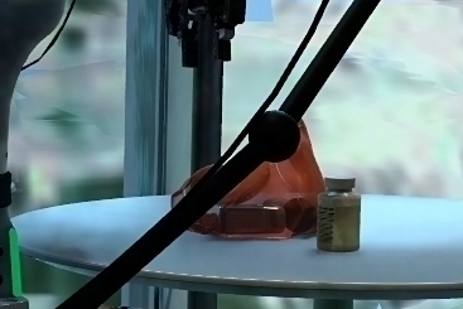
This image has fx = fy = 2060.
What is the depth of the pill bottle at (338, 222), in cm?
261.6
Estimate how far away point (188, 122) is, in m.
4.05
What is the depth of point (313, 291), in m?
2.38
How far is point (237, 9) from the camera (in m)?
2.55
